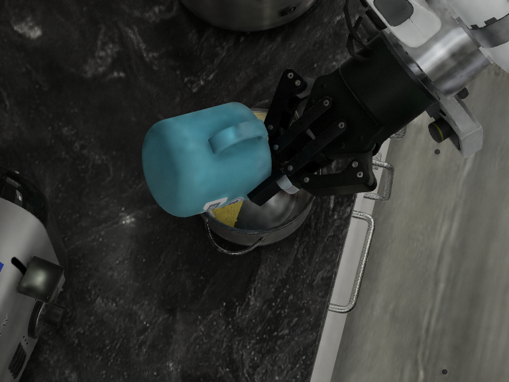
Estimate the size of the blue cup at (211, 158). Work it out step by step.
Physical size ≈ 11.1 cm
Opposite edges: (144, 176), (269, 144)
Apparent size = √((269 − 144)² + (176 − 144)²) = 129 px
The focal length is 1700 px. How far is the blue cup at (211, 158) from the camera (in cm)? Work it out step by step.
Depth = focal length × physical size ÷ apparent size = 1700 × 11.1 ÷ 129 = 146.3 cm
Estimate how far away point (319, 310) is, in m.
1.533
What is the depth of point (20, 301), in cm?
141.3
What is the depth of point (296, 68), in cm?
162.0
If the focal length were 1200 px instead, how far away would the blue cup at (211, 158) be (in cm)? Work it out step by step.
Depth = focal length × physical size ÷ apparent size = 1200 × 11.1 ÷ 129 = 103.3 cm
